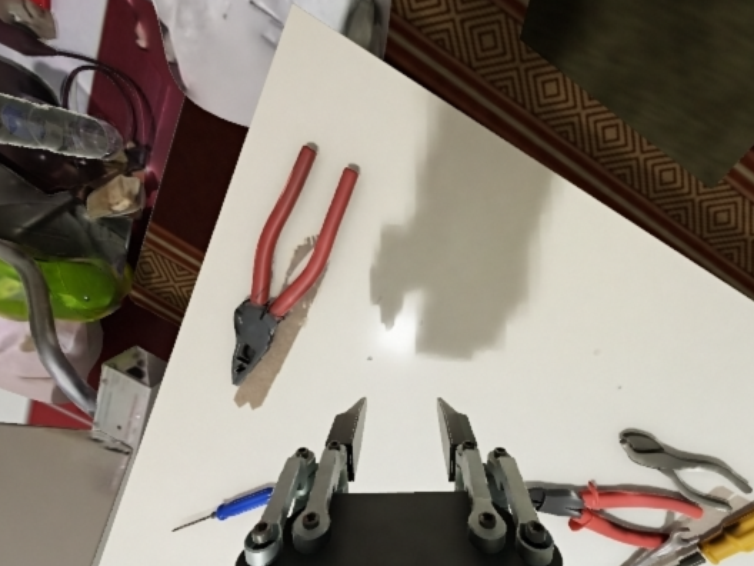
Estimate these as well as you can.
(1) How far apart sideways are the gripper tips and the slip joint pliers near (659, 456), and in what direction in metres? Tell me briefly.
Solution: About 0.208 m right.
(2) How far apart sideways are the gripper tips and the red handled side cutters near (561, 499), and in what direction in metres? Tell me briefly.
Solution: About 0.138 m right.
(3) How far apart sideways are the gripper tips and the large open spanner near (673, 542), and in what direction in metres? Tell me briefly.
Solution: About 0.234 m right.
(4) How far apart sideways are the gripper tips and the yellow screwdriver near (724, 545), and in what direction in metres? Tell me briefly.
Solution: About 0.278 m right.
(5) How far apart sideways are the gripper tips and the blue handled screwdriver near (223, 512), and in what direction in metres? Tell me briefly.
Solution: About 0.174 m left.
(6) How far apart sideways are the gripper tips and the red handled combination pliers near (252, 339), and in what direction in metres? Tell me briefly.
Solution: About 0.118 m left.
